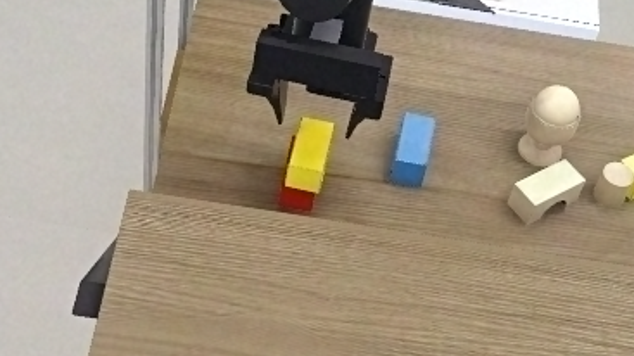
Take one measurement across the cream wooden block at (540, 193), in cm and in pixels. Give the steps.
Actual size ≈ 6.9 cm
Edges: (511, 209), (580, 174)
Size in the image = √((580 - 511)² + (209 - 174)²) = 77 px
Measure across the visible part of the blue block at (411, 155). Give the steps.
Actual size ≈ 6.7 cm
Edges: (406, 184), (419, 115)
Size in the image = √((419 - 406)² + (184 - 115)²) = 70 px
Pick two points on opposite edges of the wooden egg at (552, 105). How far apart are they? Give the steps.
Actual size ≈ 3.9 cm
Edges: (533, 105), (578, 105)
Size in the image = 578 - 533 = 45 px
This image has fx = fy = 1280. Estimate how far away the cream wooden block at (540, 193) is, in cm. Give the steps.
Depth = focal length · actual size / size in the image = 1280 · 6.9 / 77 = 114.7 cm
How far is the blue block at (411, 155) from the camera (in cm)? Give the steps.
Depth = focal length · actual size / size in the image = 1280 · 6.7 / 70 = 122.5 cm
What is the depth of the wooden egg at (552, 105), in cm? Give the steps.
Depth = focal length · actual size / size in the image = 1280 · 3.9 / 45 = 110.9 cm
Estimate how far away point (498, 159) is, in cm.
120.2
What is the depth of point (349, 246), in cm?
95.1
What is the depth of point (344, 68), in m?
0.910
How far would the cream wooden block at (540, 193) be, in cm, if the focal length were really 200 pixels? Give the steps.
Depth = focal length · actual size / size in the image = 200 · 6.9 / 77 = 17.9 cm
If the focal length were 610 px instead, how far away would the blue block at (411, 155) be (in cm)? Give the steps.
Depth = focal length · actual size / size in the image = 610 · 6.7 / 70 = 58.4 cm
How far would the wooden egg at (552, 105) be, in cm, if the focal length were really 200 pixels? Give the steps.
Depth = focal length · actual size / size in the image = 200 · 3.9 / 45 = 17.3 cm
